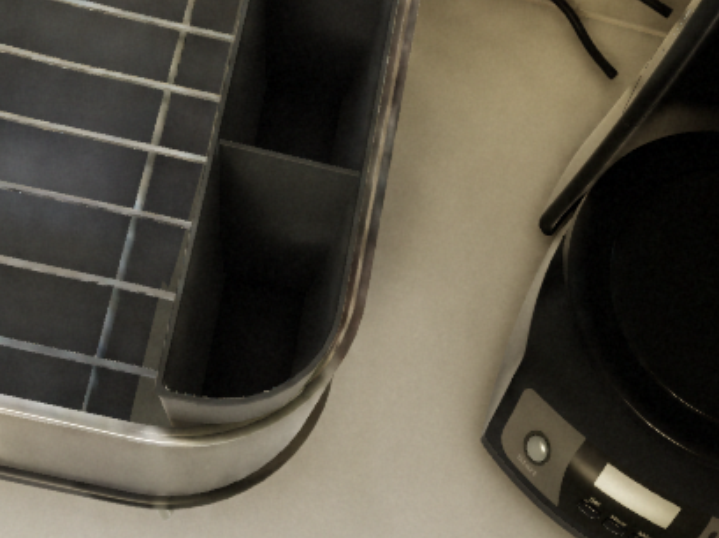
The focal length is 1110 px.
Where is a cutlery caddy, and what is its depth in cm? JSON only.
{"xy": [278, 218], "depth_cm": 39.6}
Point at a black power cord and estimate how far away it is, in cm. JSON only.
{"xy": [581, 30], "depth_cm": 58.8}
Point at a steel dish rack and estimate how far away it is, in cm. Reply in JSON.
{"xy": [150, 480], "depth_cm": 39.1}
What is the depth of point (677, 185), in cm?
51.2
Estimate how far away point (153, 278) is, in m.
0.473
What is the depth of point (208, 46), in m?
0.512
